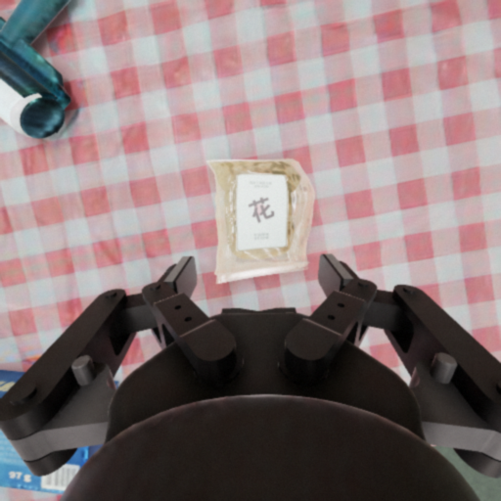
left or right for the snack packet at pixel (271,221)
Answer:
Right.
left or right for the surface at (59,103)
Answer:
Left.
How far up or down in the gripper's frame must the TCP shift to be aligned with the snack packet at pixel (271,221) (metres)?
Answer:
0.02 metres up.
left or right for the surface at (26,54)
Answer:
Left.
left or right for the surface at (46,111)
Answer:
Left.
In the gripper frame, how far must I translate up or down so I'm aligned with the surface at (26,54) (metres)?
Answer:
0.17 metres up.
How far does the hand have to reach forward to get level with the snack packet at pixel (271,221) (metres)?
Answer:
Approx. 0.05 metres.
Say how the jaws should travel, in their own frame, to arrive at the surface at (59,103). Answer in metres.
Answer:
0.21 metres left, 0.13 metres up, 0.13 metres forward.
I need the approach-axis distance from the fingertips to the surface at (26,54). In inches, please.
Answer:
Approx. 6 inches.
